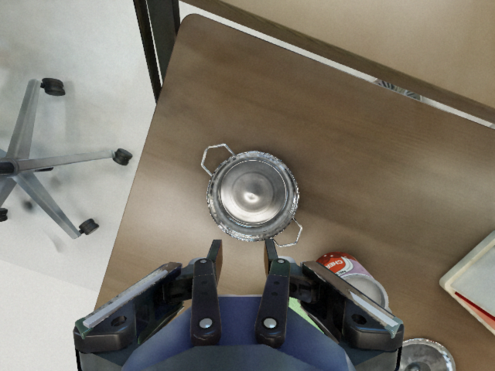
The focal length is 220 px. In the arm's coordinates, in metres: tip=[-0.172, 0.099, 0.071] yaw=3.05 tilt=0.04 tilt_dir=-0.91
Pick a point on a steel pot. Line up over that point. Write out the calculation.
Steel pot: at (270, 192)
Where the gripper would land: (246, 221)
Gap right in the image ≈ 0.029 m
Gap up in the image ≈ 0.036 m
Image right, in the arm's axes = (cos(yaw), sin(yaw)) = (cos(3.05), sin(3.05)) = (-0.996, 0.091)
Image up, in the arm's axes = (-sin(yaw), cos(yaw)) = (-0.091, -0.996)
Move = gap right × image right + gap up × image up = 0.029 × (-0.996, 0.091) + 0.036 × (-0.091, -0.996) = (-0.032, -0.033) m
New position = tip + move = (-0.172, 0.099) + (-0.032, -0.033) = (-0.204, 0.066) m
Length of the move = √((-0.032)² + (-0.033)²) = 0.046 m
Lined up before moving (within 0.02 m)? 0.046 ≥ 0.02, so no
